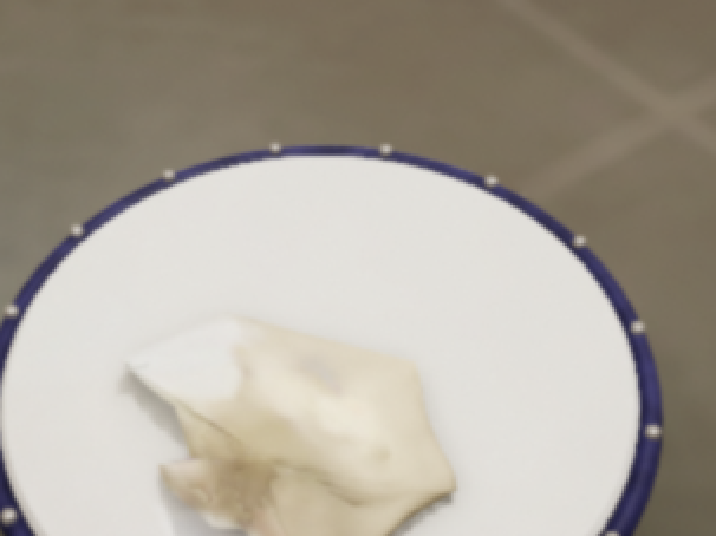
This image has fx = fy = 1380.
(1) Please report the distance between the lens and the cream cloth at (249, 419).
A: 43 centimetres B: 77 centimetres
Solution: B
(2) Pixel (320, 197) is how far from the camera?
A: 94 centimetres B: 45 centimetres
Solution: A
(3) Give the depth of pixel (379, 402) relative to the camera.
A: 79 centimetres B: 38 centimetres
Solution: A
(4) How far are the cream cloth at (249, 419) and pixel (379, 402) from each other?
A: 8 centimetres B: 16 centimetres
Solution: A
